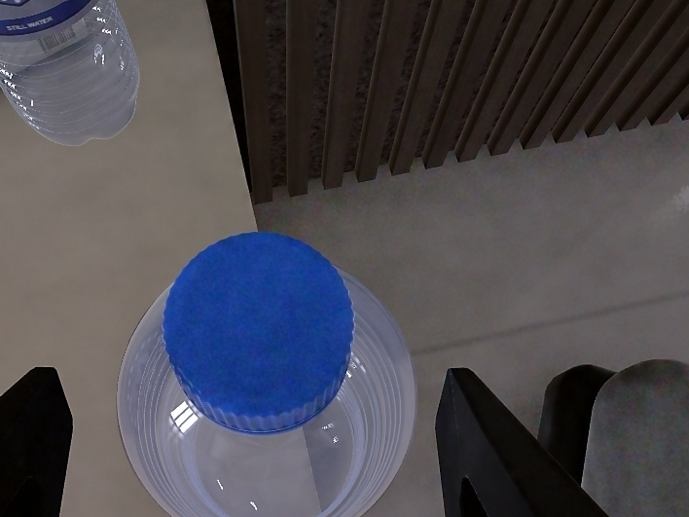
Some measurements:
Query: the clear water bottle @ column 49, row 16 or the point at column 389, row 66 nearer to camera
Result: The clear water bottle @ column 49, row 16
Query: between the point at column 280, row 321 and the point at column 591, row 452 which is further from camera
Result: The point at column 591, row 452
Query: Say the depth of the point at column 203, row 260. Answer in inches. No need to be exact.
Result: 4 inches
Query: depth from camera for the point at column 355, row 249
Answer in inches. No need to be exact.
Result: 25 inches
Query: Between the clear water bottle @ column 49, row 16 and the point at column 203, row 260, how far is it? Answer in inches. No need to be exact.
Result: 7 inches
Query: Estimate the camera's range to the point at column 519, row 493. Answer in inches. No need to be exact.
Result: 3 inches
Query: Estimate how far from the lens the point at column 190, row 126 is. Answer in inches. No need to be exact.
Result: 13 inches
